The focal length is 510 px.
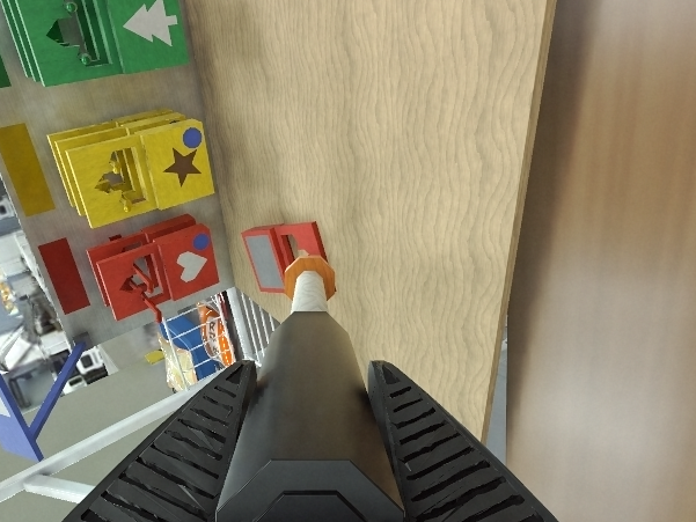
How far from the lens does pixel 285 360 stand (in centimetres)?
10.5

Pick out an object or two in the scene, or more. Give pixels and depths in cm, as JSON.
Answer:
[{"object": "yellow block", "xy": [178, 153], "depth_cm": 42.0}, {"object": "green block", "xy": [156, 26], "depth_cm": 37.6}]

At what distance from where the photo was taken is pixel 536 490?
372 millimetres

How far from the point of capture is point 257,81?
42.3cm

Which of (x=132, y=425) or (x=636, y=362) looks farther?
(x=132, y=425)

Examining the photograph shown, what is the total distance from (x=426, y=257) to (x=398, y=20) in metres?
0.143

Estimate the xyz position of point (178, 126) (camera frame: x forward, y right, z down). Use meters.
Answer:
(0.415, -0.140, -0.111)

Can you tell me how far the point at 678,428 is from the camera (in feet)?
0.899

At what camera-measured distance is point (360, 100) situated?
0.335 m

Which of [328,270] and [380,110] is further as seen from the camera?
[380,110]

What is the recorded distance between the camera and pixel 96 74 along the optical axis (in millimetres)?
366

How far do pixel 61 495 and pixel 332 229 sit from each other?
430mm

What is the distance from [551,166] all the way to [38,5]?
338mm

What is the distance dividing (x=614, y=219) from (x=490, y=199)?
6.0cm

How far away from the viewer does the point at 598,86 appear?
245 millimetres

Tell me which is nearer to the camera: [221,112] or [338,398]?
[338,398]

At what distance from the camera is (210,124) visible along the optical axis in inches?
20.58

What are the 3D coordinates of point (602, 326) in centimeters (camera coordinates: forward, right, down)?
(28.6, 13.8, 3.6)
